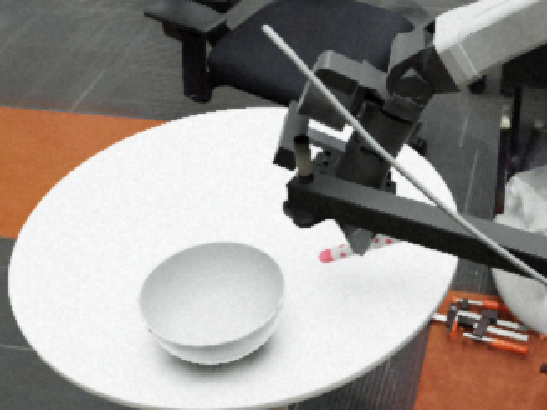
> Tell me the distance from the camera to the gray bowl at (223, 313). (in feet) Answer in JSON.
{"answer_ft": 3.5}
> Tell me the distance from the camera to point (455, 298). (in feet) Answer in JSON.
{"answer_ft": 6.7}
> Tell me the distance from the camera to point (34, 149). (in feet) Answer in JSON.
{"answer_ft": 9.0}
